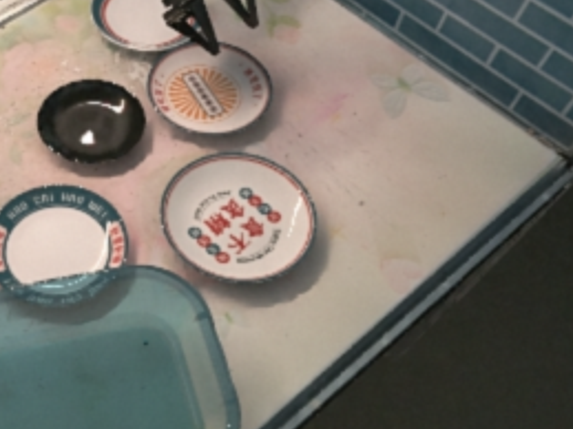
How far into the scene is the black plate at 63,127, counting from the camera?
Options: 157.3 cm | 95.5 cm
95.5 cm

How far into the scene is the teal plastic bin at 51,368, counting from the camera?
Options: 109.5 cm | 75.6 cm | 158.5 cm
75.6 cm

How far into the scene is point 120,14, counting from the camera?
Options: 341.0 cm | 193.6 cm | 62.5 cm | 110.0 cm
110.0 cm

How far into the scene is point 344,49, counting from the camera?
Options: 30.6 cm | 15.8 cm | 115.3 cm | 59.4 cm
115.3 cm

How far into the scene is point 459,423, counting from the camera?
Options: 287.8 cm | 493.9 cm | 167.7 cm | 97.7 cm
167.7 cm

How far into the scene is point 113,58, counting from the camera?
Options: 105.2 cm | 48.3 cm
105.2 cm

